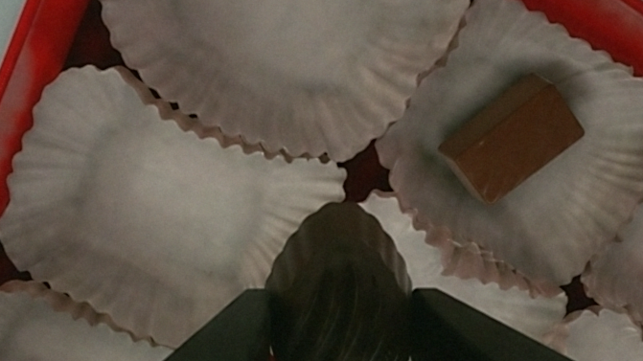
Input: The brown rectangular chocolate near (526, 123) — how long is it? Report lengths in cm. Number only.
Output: 3.5
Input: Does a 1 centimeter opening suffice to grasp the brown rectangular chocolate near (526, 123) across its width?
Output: No
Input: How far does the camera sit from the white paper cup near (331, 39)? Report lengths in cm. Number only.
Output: 18.1
